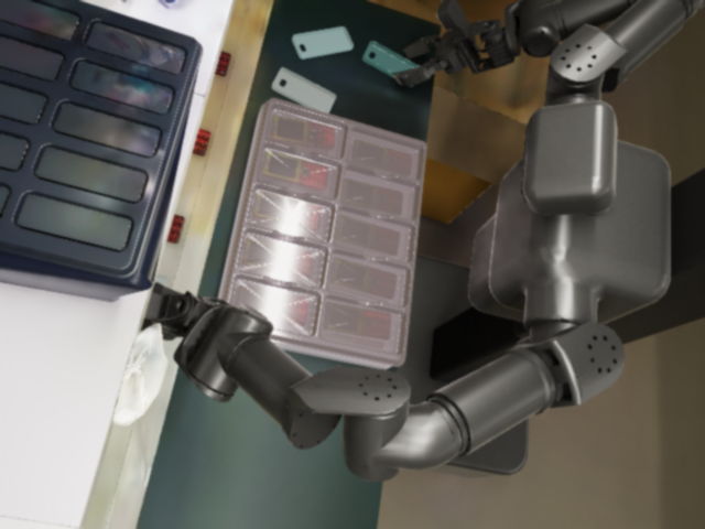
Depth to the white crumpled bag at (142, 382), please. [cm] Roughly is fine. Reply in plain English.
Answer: Looks like 76 centimetres.
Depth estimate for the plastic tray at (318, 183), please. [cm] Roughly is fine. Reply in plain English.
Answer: Roughly 131 centimetres from the viewpoint.
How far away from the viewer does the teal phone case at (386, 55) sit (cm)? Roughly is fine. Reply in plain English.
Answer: Maybe 155 centimetres.
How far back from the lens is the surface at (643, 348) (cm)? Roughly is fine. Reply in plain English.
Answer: It's about 243 centimetres away.
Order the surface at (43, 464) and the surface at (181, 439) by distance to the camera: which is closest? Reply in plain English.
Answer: The surface at (43, 464) is nearer.
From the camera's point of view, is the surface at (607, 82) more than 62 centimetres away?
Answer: Yes.
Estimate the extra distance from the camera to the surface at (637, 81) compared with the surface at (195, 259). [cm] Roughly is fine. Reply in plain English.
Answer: 166 centimetres.
